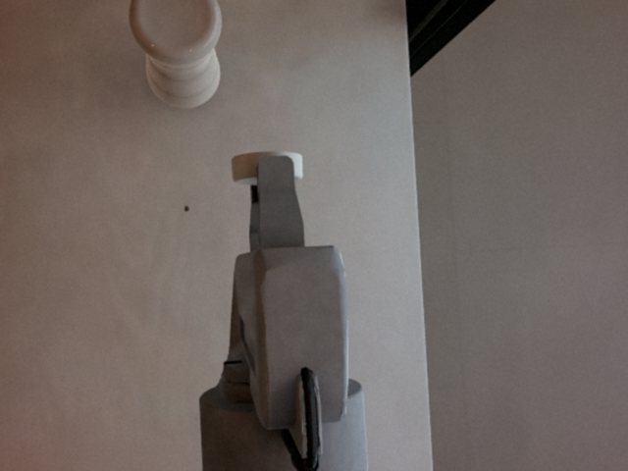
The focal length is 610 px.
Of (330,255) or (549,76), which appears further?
(549,76)

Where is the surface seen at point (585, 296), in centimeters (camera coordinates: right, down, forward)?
(64.3, 14.5, 143.9)

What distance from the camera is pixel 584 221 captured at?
1.445m

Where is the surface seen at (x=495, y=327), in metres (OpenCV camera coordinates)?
(0.417, 0.211, 1.398)

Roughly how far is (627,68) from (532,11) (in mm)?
278

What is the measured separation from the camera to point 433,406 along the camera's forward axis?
1.367 m

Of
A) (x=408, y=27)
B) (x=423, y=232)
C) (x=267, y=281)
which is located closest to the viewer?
(x=267, y=281)

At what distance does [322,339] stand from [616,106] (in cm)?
148.0

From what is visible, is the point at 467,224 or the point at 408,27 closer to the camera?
the point at 408,27

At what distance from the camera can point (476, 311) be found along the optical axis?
1.392m

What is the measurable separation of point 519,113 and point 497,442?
764mm

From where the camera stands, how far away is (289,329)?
23.1 centimetres

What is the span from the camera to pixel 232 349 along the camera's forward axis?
39.6cm

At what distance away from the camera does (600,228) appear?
1.452 m

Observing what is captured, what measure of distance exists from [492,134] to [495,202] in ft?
0.519

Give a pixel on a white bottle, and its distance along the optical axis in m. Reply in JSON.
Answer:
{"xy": [195, 69], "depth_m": 0.480}

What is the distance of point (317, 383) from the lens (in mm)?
231

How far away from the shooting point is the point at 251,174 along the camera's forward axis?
0.313 meters
